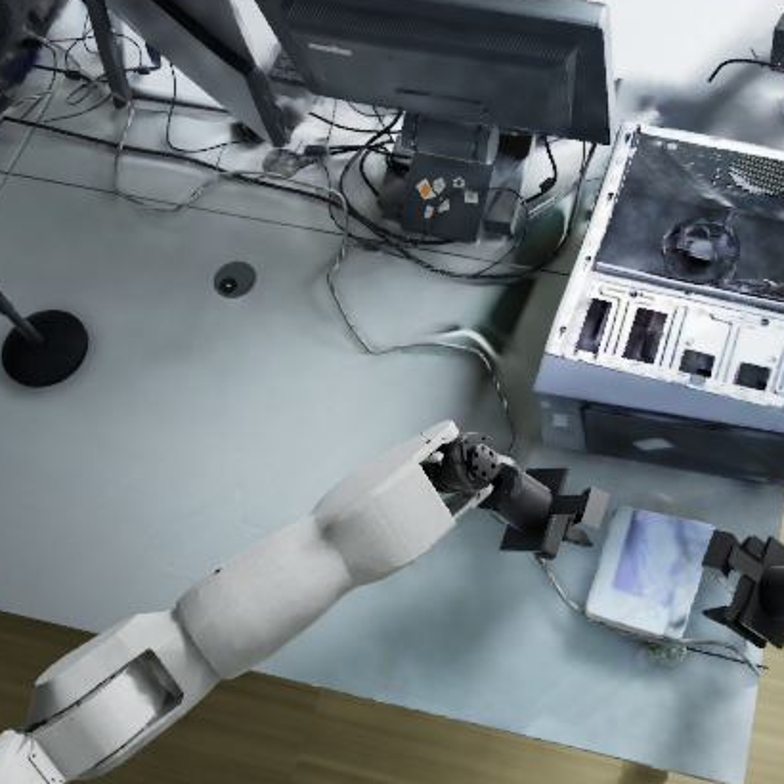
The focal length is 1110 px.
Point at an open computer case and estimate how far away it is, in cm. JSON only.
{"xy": [773, 253], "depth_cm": 149.7}
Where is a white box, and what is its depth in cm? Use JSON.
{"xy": [635, 565], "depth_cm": 128.6}
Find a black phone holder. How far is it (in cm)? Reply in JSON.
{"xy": [50, 354], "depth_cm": 145.8}
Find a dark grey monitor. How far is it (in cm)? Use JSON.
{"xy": [542, 67], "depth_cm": 128.2}
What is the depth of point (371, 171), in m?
1.61
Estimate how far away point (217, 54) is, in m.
1.41
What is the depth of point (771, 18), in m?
1.72
